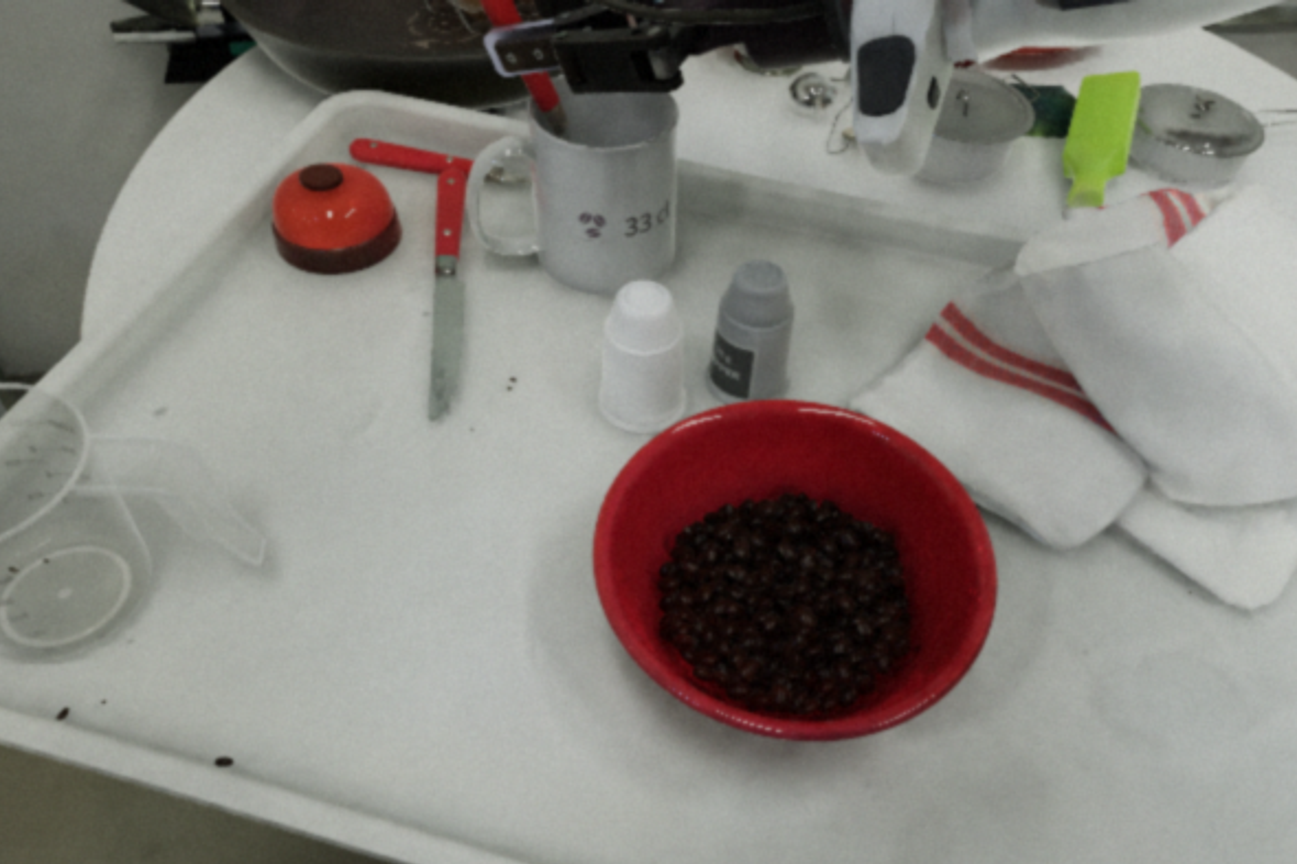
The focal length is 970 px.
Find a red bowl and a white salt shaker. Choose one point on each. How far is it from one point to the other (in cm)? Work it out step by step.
Red bowl: at (913, 506), depth ≈ 43.1 cm
White salt shaker: at (632, 363), depth ≈ 46.0 cm
Gap in the image plane ≈ 14.4 cm
Depth gap = 46.0 - 43.1 = 2.9 cm
Straight-line distance = sqrt(gap in the image plane^2 + depth gap^2) = sqrt(14.4^2 + 2.9^2) = 14.7 cm
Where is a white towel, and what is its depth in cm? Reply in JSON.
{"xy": [1113, 381], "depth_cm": 46.8}
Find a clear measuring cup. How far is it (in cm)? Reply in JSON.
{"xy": [31, 577], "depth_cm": 34.8}
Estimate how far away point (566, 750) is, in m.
0.384
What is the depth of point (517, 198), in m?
0.612
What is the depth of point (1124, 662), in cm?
42.9
